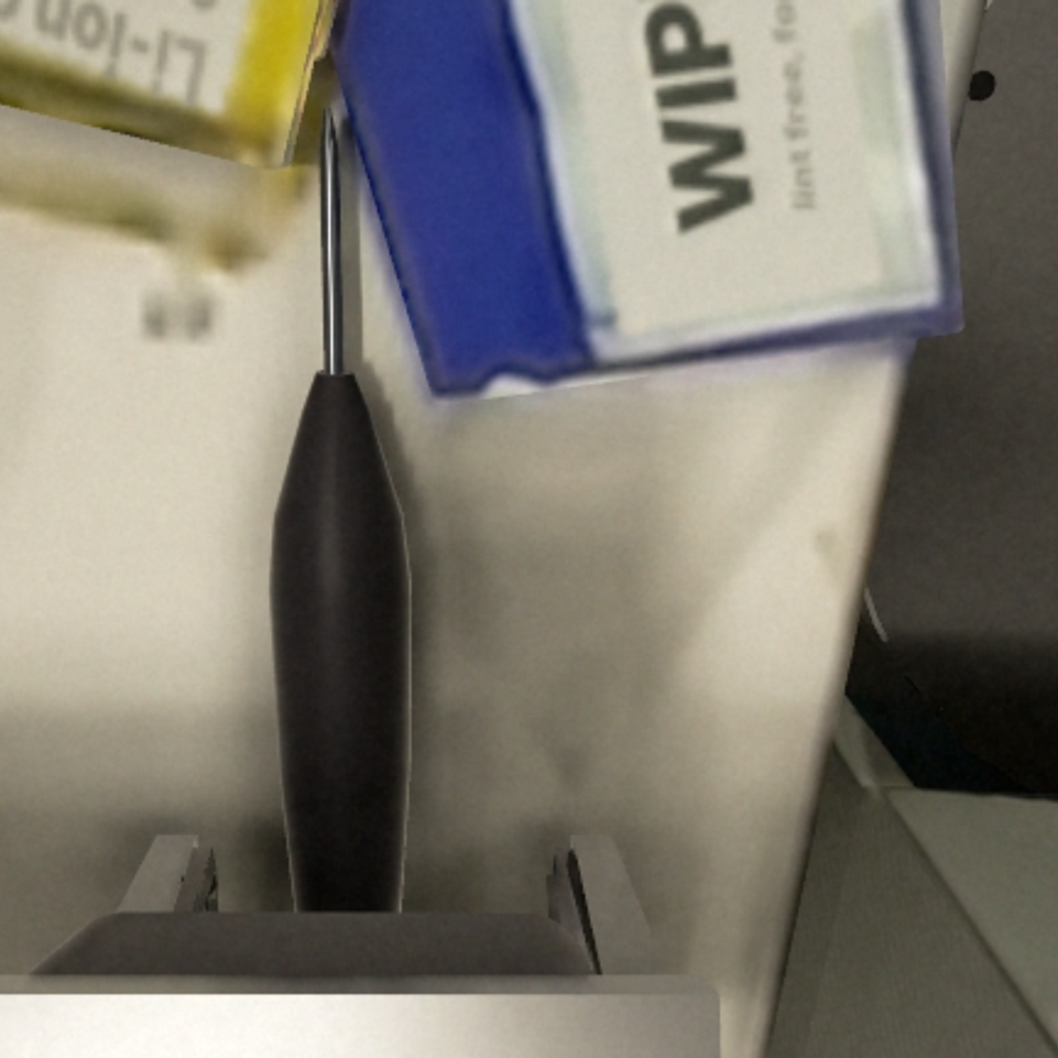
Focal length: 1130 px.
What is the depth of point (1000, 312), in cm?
51.3
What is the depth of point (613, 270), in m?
0.108
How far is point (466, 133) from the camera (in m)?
0.104
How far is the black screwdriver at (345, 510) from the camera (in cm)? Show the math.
Real size: about 1.2 cm
Endpoints: (274, 510), (401, 510)
Size in the image = 401 - 274 = 127 px
Depth = focal length * real size / size in the image = 1130 * 1.2 / 127 = 10.7 cm
